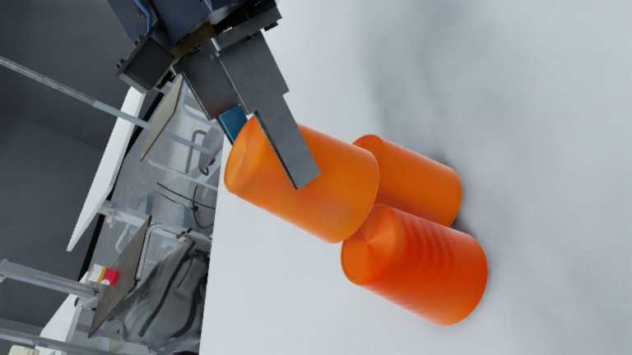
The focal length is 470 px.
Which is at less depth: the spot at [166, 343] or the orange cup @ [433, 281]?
the orange cup @ [433, 281]
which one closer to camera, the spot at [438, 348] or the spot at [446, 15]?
the spot at [438, 348]
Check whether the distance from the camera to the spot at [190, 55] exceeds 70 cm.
no
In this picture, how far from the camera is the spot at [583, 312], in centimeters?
roughly 25.5 cm
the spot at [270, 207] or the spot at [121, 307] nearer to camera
the spot at [270, 207]
